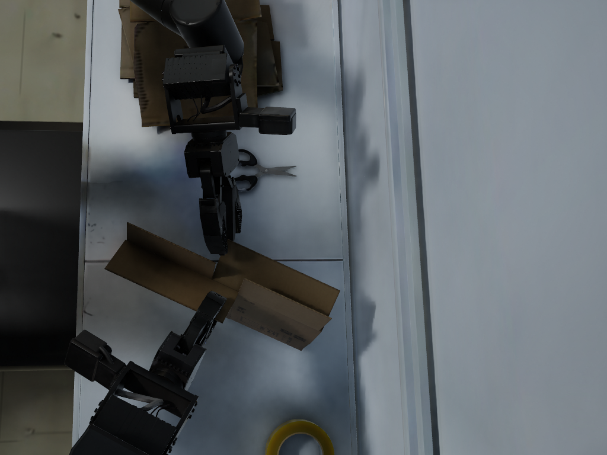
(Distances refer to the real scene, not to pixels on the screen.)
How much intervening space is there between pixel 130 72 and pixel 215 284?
19.44 inches

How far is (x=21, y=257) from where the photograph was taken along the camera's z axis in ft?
4.835

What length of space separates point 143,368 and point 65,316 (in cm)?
70.5

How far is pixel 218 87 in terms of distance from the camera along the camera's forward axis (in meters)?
0.892

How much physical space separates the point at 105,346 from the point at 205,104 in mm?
353

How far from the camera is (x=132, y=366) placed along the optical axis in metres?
0.828

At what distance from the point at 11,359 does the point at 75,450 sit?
0.834 metres

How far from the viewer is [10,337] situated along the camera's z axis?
1.437m

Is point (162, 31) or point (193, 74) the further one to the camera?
point (162, 31)

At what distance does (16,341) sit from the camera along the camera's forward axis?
1.437m

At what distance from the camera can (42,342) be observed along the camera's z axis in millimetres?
1443

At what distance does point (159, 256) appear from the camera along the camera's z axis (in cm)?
102.8

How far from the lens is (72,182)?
151.9 centimetres

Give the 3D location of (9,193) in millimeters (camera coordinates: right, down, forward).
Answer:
(-665, -77, 1499)

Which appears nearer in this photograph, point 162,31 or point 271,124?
point 271,124

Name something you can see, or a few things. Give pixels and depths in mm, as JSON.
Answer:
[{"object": "yellow tape roll", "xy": [275, 448], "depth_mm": 1141}, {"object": "brown cardboard box", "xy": [297, 307], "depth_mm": 980}, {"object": "black handled scissors", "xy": [274, 172], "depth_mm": 1281}]

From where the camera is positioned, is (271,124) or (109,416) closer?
(109,416)

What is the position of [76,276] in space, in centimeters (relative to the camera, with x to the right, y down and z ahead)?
(-50.7, 10.9, 147.9)
